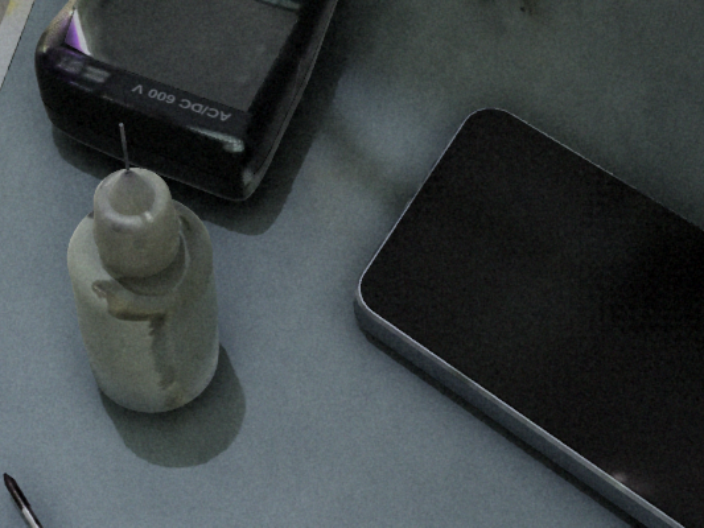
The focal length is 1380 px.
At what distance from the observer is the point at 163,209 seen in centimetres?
27.0

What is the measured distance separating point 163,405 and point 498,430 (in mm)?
79

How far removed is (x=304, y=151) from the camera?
36.4 centimetres

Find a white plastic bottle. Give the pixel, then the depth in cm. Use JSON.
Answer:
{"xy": [164, 331], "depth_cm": 29.0}

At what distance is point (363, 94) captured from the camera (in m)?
0.374

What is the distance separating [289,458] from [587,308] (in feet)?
0.261

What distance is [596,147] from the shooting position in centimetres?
37.0

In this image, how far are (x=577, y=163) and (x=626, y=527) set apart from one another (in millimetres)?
94

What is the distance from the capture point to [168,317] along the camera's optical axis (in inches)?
11.22

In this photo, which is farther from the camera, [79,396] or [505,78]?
[505,78]

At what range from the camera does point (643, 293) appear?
1.097 feet

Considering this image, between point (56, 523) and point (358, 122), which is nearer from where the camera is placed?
point (56, 523)

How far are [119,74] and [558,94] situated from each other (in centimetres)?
12.1

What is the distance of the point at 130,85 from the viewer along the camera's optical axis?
334mm

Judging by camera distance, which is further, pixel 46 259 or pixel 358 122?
pixel 358 122

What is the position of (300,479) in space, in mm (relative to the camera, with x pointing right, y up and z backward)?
(-12, -50, -317)

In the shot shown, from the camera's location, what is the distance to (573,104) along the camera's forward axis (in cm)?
37.7

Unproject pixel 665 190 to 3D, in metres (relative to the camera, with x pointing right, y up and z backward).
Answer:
(0.082, 0.019, -0.364)
